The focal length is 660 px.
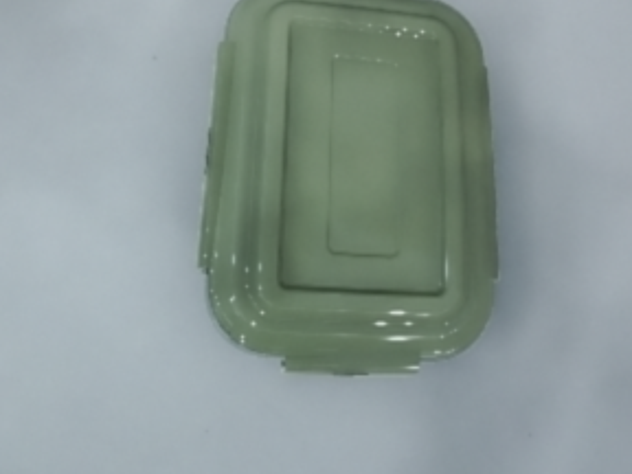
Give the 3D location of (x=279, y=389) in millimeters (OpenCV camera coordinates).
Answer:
(-14, 63, 265)

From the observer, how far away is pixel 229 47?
0.752 ft

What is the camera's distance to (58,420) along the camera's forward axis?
0.812ft

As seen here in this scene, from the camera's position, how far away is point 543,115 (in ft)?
1.014

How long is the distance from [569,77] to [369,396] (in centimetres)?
18.8

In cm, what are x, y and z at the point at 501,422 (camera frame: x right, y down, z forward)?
(8.3, 8.3, 27.8)

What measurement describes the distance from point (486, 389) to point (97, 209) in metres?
0.185

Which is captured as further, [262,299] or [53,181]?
[53,181]

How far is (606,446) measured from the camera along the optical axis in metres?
0.285

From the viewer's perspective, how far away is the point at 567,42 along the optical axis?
32.0cm

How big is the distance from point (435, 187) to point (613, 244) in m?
0.131

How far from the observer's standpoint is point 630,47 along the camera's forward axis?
328 millimetres

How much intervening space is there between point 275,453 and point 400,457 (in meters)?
0.053

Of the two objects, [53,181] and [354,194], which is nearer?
[354,194]

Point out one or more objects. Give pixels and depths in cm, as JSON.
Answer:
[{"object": "green lid", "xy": [385, 145], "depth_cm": 22.9}]

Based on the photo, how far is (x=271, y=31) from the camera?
22.7 cm

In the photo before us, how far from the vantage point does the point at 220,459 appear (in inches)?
10.09
